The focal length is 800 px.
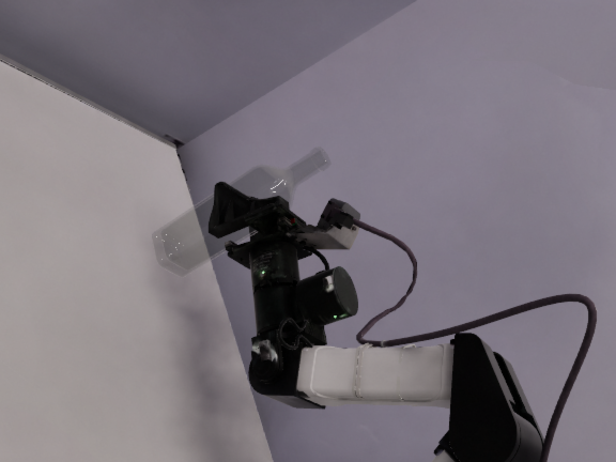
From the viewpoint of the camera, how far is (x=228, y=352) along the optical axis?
111.9 cm

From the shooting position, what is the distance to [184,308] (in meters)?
1.073

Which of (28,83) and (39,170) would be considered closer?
(39,170)

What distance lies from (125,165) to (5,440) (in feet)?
1.621

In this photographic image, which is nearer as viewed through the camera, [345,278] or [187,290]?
[345,278]

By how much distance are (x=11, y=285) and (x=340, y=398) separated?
353mm

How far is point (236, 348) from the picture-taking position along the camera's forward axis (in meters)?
1.146

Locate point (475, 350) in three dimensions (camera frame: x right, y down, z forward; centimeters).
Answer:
(15.4, 11.0, 74.0)

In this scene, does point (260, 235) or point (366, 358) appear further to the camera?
point (260, 235)

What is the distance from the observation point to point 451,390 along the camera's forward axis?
2.415 feet

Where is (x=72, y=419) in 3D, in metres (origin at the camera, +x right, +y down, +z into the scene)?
(-0.232, 0.186, 0.791)

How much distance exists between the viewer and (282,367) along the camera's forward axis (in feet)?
2.810

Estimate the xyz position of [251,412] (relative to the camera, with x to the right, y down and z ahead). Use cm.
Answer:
(-7.7, 24.7, 109.7)

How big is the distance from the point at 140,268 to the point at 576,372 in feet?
1.863

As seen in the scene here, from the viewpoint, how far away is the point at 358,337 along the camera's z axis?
34.60 inches

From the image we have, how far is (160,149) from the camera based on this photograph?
1.235 m

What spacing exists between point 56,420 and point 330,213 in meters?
0.364

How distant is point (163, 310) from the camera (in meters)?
1.026

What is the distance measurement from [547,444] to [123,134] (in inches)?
28.70

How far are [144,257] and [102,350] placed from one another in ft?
0.632

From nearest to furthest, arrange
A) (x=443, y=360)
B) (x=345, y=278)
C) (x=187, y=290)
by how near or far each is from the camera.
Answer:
(x=443, y=360), (x=345, y=278), (x=187, y=290)

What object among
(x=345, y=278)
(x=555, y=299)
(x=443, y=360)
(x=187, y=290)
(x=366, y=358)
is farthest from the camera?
(x=187, y=290)

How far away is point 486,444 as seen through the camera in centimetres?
70.1
